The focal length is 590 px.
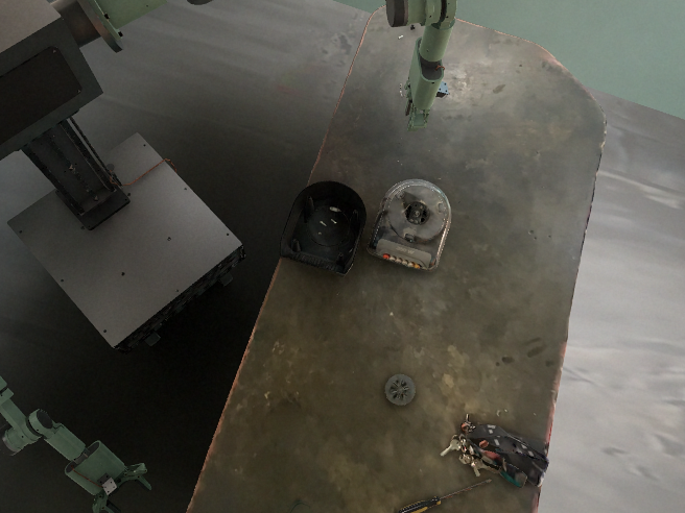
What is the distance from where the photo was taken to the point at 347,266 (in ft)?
3.82

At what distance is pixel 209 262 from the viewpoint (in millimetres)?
1986

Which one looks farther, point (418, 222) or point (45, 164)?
point (45, 164)

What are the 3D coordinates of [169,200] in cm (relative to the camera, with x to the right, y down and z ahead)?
(-59.7, -19.2, 205.3)

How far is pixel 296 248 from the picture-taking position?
1163mm

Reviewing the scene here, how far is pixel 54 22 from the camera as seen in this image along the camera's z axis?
1051 millimetres

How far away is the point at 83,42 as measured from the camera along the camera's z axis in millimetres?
1172

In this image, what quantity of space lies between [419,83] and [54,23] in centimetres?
65.1

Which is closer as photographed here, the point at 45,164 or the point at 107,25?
the point at 107,25

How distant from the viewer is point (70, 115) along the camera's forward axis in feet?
4.10

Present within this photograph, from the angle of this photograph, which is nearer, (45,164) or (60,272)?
(45,164)

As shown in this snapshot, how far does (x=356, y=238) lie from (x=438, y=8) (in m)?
0.47

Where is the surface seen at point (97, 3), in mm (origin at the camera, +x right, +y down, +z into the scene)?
(-460, -476, 1133)

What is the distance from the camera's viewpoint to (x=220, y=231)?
6.642 ft

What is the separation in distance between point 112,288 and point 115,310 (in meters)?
0.08

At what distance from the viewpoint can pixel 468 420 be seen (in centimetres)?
109.1

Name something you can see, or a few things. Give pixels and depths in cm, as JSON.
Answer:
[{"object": "grey round disc", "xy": [403, 392], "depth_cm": 109.7}, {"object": "keys", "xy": [517, 455], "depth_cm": 107.5}, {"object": "black base cover", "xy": [323, 241], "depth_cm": 120.0}, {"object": "grey blender housing", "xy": [412, 212], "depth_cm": 114.9}]

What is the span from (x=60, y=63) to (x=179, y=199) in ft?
3.13
